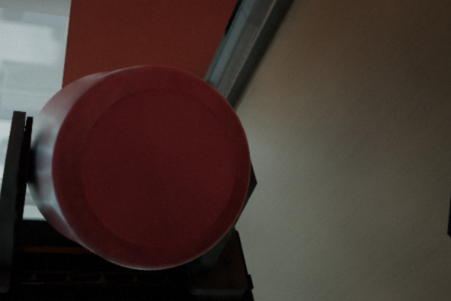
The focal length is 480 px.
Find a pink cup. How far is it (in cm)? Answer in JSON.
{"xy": [114, 144], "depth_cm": 12.7}
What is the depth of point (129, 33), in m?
0.96
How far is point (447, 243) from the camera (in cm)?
49.1
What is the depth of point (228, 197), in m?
0.13
